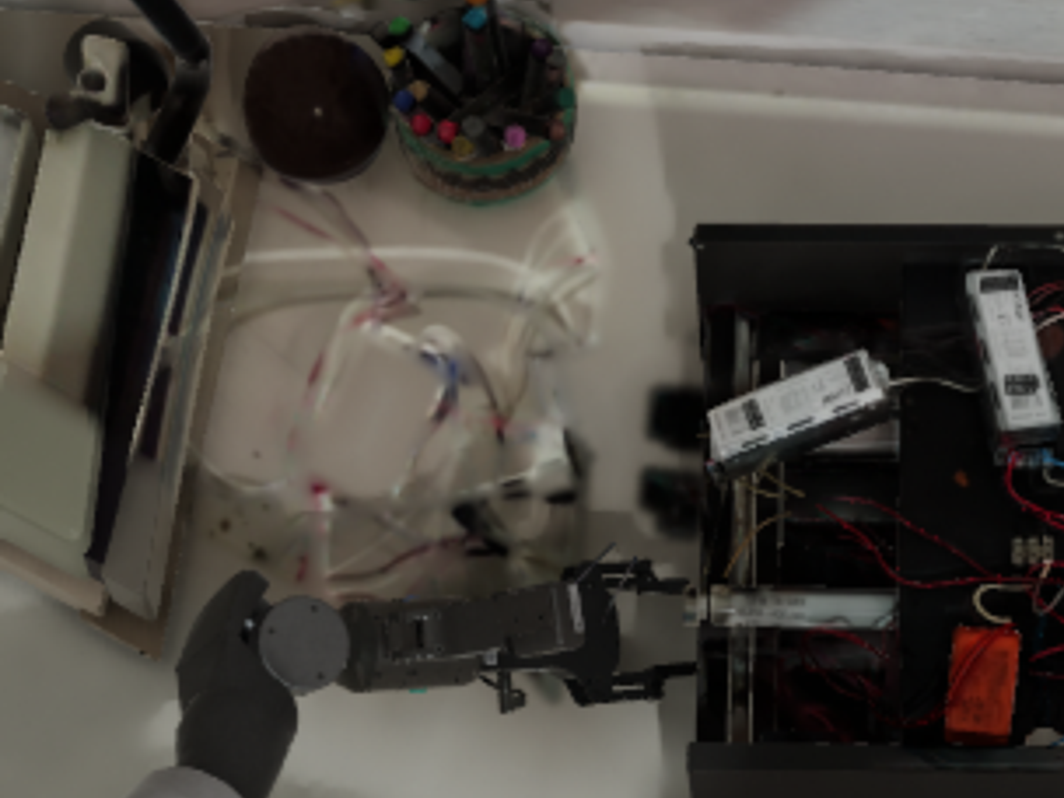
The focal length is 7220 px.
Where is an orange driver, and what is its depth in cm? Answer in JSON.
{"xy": [978, 691], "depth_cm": 440.4}
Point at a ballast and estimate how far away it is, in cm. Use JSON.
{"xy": [1023, 404], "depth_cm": 444.5}
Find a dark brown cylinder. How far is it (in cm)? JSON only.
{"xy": [334, 103], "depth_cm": 469.5}
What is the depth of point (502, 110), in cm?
469.8
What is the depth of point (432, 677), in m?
4.516
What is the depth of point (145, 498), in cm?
459.0
